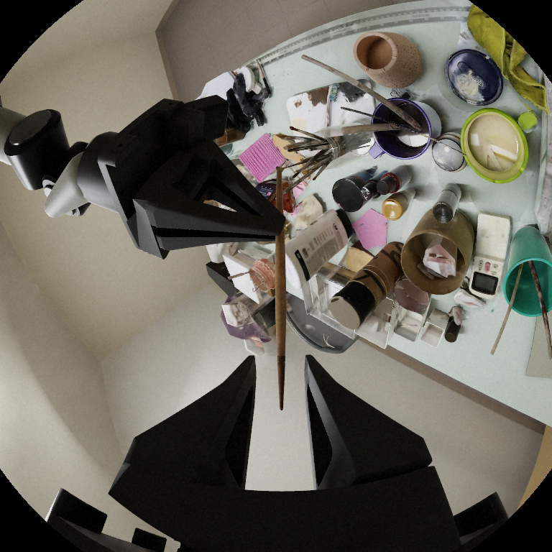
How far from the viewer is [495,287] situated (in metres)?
0.275

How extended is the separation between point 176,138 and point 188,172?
0.079 ft

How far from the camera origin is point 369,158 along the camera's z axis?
0.365m

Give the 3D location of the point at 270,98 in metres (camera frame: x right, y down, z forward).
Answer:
(-0.013, -0.424, 0.440)

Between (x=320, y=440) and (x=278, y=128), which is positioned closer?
(x=320, y=440)

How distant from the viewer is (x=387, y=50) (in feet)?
0.670

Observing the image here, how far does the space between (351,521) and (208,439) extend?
36mm

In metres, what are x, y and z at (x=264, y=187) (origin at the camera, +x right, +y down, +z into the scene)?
(-0.029, -0.228, 0.571)

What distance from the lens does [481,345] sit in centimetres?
35.7

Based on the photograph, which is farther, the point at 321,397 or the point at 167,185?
the point at 167,185

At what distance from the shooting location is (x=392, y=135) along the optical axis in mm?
276

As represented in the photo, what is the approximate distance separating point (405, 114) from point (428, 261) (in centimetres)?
24.2

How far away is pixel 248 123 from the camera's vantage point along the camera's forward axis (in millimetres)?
531

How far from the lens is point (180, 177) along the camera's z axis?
121 millimetres

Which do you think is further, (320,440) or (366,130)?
(366,130)

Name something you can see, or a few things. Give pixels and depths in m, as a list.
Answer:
- speckled pot (394, 56): 0.171 m
- navy blue lid (462, 91): 0.170 m
- brown cylindrical container (421, 238): 0.377 m
- lime green mug (488, 134): 0.165 m
- tall brown black cylinder (382, 269): 0.382 m
- thin wooden paintbrush (280, 254): 0.138 m

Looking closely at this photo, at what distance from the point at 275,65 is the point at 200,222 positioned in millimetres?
504

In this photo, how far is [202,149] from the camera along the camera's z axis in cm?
12.5
